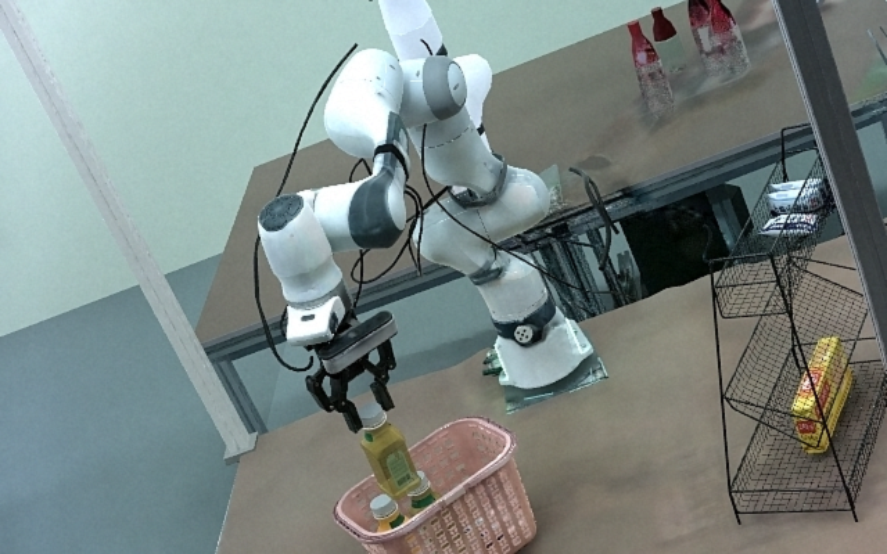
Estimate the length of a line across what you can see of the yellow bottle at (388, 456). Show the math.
Actual size ~ 6.4 cm
Opposite edges: (370, 465), (407, 449)
Size in the image = sqrt((407 - 370)**2 + (465 - 449)**2) = 40 px
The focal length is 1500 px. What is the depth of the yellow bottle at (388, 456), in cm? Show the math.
Depth = focal length * actual size / size in the image = 1500 * 6.4 / 40 = 240.0 cm
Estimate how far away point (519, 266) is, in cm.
271.3
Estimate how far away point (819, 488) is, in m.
2.23
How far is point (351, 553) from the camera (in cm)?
258.0
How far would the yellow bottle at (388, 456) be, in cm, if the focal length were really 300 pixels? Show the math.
Depth = focal length * actual size / size in the image = 300 * 6.4 / 40 = 48.0 cm
